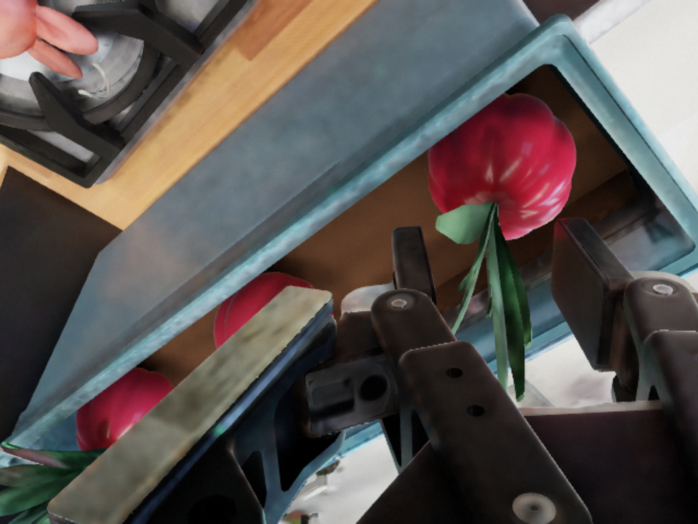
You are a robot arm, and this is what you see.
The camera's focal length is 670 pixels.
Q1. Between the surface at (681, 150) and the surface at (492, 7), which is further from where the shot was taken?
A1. the surface at (681, 150)

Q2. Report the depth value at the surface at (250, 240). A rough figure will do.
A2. approximately 21 cm

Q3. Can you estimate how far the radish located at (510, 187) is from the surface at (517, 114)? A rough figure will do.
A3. approximately 2 cm

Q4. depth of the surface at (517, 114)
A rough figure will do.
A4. approximately 17 cm

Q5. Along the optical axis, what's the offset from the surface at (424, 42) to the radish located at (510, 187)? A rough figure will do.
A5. approximately -3 cm

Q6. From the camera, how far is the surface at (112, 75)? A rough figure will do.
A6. approximately 31 cm

